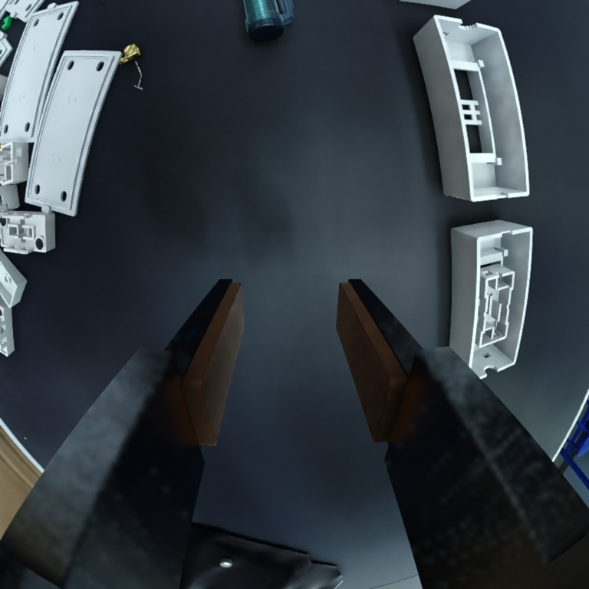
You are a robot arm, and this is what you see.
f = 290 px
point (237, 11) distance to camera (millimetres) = 80
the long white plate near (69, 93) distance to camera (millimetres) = 82
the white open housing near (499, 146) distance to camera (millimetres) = 101
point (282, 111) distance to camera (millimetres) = 100
